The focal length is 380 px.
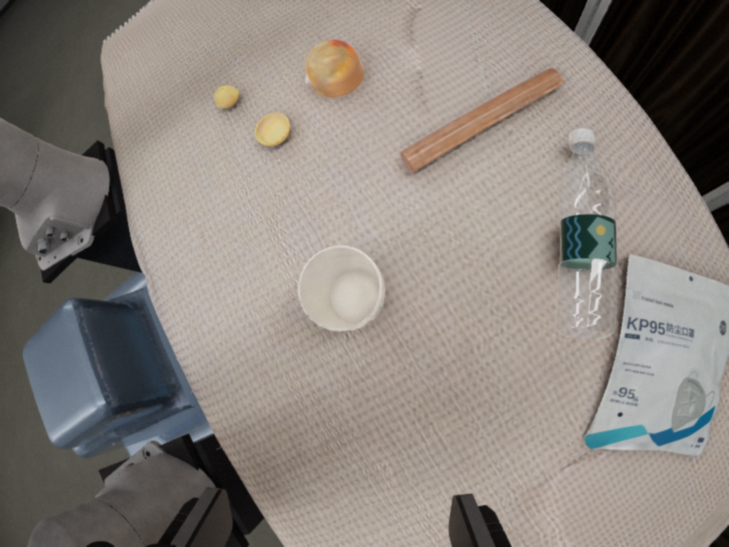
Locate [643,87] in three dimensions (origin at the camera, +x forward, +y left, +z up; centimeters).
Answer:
(61.3, -63.3, 42.1)

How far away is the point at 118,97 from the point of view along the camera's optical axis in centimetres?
53.1

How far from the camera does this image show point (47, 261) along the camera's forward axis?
1.584 ft

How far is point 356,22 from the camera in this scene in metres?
0.468

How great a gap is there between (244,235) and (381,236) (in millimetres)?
168

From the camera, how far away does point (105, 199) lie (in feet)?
1.563

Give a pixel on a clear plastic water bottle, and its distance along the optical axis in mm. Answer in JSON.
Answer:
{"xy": [581, 308], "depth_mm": 312}

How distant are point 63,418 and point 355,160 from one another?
587 millimetres

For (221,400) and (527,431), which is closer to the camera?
(527,431)

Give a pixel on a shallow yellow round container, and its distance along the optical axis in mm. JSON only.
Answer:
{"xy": [272, 127], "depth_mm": 453}

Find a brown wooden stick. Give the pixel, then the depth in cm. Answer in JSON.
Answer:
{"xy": [472, 121], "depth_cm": 38.8}

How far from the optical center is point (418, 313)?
39.7 cm

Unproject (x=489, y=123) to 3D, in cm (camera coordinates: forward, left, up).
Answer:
(39.5, -14.5, 17.3)

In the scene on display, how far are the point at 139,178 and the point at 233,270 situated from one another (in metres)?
0.236

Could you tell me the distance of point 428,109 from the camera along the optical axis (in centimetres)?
42.8

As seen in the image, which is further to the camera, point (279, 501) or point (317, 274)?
point (279, 501)

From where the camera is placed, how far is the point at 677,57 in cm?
47.0

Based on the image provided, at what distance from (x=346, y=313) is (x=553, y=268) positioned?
232mm

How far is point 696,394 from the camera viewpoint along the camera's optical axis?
0.300 m

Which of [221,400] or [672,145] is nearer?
[221,400]
